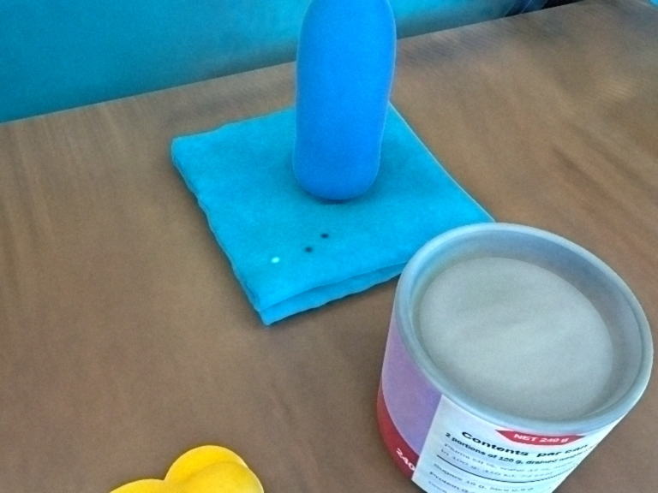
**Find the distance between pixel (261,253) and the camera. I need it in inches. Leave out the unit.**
8.9

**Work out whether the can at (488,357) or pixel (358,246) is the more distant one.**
pixel (358,246)

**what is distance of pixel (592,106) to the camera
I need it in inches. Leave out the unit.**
12.9

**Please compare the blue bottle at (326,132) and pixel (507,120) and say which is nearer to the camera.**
blue bottle at (326,132)

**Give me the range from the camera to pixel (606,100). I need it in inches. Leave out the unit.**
13.1

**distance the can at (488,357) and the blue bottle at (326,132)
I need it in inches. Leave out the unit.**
4.0

